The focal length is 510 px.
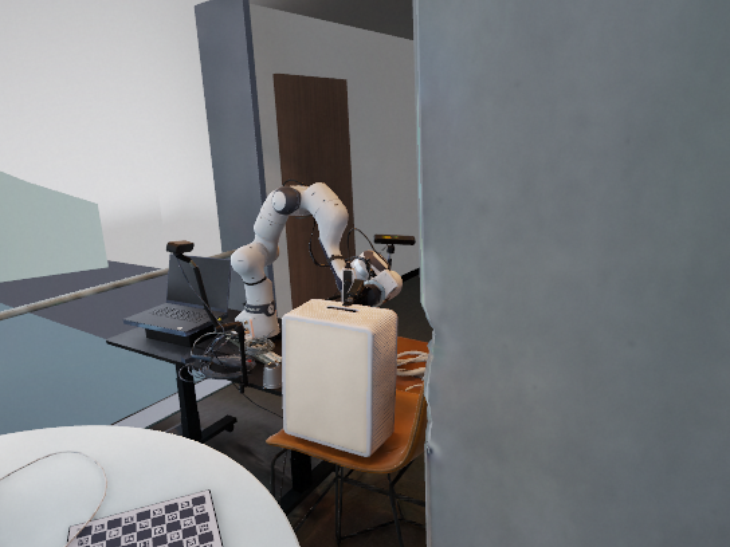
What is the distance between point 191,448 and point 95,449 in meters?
0.177

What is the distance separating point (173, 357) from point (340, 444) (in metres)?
0.986

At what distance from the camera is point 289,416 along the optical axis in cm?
145.2

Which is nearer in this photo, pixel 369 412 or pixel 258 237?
pixel 369 412

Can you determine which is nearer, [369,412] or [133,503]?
[133,503]

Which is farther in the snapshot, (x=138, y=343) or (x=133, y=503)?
(x=138, y=343)

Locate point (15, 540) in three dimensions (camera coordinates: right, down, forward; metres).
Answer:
(-0.493, 0.380, 0.682)

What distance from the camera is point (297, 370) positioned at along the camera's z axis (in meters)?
1.412

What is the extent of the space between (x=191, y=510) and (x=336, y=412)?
0.668 m

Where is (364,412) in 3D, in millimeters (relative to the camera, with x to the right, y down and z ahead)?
(-6, 366, 1349)

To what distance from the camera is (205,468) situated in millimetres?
841

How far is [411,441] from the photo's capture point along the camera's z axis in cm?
130.8

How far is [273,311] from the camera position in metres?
2.093

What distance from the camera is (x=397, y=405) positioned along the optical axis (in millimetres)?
1683

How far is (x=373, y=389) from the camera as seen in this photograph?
1.335 meters

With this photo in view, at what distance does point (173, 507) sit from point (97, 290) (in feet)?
6.937

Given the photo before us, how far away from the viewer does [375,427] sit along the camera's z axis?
1.366 meters

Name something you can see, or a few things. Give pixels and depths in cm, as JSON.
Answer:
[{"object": "white plastic bin", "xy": [338, 400], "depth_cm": 137.2}, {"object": "brown leather chair", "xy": [391, 461], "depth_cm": 135.6}]
